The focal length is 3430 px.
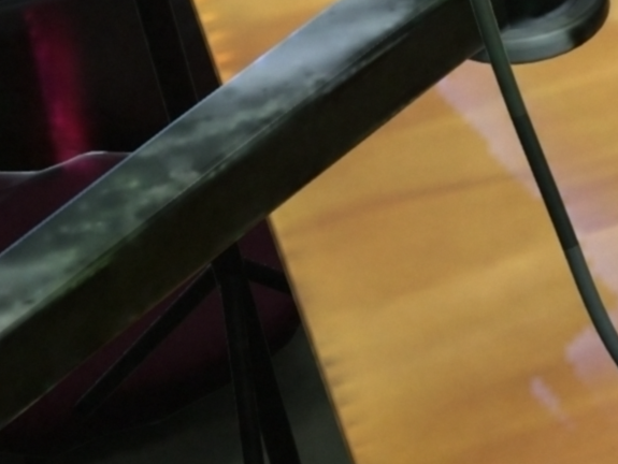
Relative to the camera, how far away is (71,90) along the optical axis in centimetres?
223.5

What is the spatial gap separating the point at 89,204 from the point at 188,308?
1.119 m

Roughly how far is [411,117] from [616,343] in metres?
0.402

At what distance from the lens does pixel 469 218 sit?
3.881ft

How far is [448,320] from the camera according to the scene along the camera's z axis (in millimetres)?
1151

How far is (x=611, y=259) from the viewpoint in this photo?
1.157 metres

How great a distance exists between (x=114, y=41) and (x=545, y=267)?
3.663 feet

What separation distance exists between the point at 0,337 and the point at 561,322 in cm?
37.6

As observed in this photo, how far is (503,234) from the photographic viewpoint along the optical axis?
46.24 inches

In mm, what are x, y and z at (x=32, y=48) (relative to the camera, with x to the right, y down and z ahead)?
(-180, -120, 2251)

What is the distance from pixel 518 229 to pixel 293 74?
344 millimetres

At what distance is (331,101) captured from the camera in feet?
2.759

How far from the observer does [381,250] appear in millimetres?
1180

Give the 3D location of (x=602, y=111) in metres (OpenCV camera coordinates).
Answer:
(0.103, -0.043, 1.208)

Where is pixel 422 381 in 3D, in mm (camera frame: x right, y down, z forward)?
(38, 49, 1134)

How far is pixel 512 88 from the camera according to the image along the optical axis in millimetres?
807

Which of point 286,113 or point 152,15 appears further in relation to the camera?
point 152,15

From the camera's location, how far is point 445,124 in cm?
121.8

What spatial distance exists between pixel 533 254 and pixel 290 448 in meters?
0.839
